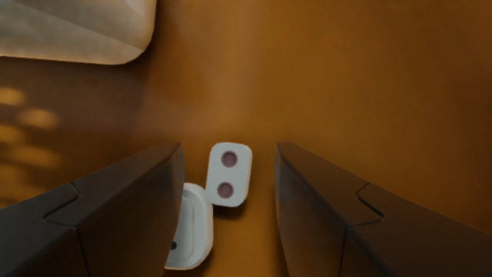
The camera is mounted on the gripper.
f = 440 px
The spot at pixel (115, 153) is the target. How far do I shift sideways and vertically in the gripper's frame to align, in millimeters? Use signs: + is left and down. [34, 12]
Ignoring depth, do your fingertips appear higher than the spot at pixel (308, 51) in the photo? no
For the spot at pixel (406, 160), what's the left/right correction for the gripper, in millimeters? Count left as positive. -48
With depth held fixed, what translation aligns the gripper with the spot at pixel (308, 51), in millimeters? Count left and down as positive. [-22, -16]
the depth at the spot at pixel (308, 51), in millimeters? 123
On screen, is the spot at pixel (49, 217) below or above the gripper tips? below
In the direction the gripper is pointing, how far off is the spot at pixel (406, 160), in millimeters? 11
